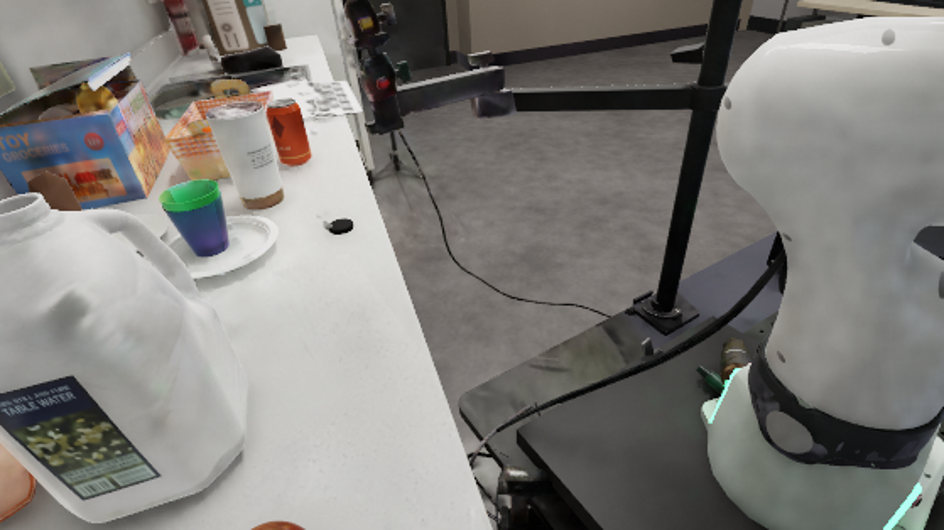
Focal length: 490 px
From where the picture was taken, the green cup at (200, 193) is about 28.8 inches away.
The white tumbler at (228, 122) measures 3.2 inches across.
